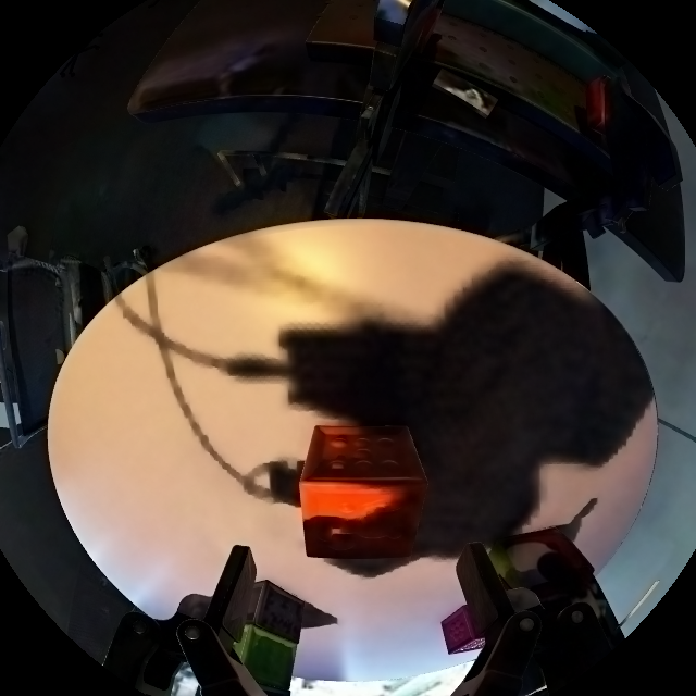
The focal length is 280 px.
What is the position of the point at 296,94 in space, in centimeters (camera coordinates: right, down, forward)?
(-3.7, -18.1, 13.6)

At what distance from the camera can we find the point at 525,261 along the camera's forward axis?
0.440ft

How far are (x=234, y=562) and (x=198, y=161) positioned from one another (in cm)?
159.4

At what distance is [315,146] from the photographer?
1045 mm

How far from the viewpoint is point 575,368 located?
5.80 inches

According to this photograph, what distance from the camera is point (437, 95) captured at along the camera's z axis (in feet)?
0.44

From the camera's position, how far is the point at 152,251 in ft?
3.68

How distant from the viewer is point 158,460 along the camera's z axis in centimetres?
16.5

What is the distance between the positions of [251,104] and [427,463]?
291 mm

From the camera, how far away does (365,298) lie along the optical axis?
140mm

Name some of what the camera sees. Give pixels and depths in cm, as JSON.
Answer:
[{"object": "orange block", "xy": [381, 493], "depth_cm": 10.4}, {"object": "grey block", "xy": [272, 607], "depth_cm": 16.7}]

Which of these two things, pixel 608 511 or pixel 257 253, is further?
pixel 608 511

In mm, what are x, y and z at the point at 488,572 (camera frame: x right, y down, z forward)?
(50, 80, 66)

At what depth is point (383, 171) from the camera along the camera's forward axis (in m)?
0.78

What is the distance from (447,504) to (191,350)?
0.653ft

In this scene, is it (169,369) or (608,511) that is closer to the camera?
(169,369)

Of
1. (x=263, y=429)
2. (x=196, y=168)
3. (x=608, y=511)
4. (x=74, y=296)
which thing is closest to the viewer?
(x=263, y=429)

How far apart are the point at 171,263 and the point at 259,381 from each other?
8.9 centimetres
